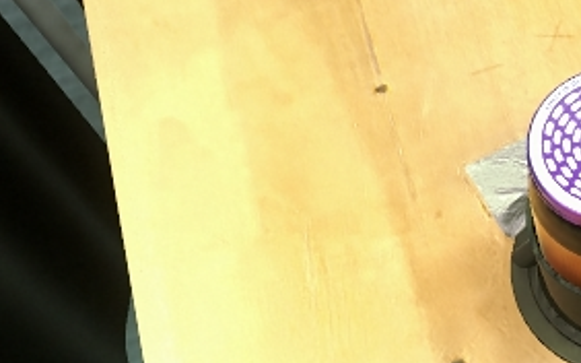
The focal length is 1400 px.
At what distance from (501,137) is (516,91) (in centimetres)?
2.6

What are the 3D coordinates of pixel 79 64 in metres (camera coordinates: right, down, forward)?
(-0.216, -0.119, 1.424)

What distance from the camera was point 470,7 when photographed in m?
0.73

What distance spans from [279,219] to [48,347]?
0.68 metres

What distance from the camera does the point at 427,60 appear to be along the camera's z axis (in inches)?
28.48

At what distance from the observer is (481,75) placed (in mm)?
712

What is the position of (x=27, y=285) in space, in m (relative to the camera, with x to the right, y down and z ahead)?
(-0.256, 0.101, 1.362)

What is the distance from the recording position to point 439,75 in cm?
71.8

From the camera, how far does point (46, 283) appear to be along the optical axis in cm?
143.6

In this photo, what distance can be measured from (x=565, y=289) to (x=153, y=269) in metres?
0.22

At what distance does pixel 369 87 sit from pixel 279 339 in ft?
0.46

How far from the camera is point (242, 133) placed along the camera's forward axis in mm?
732

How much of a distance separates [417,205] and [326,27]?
0.384 ft

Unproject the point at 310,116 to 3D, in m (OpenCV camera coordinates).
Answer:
(0.010, -0.034, 0.727)

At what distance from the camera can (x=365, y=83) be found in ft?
2.38

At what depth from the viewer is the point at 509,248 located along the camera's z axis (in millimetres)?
670

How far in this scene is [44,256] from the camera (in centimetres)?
144.8
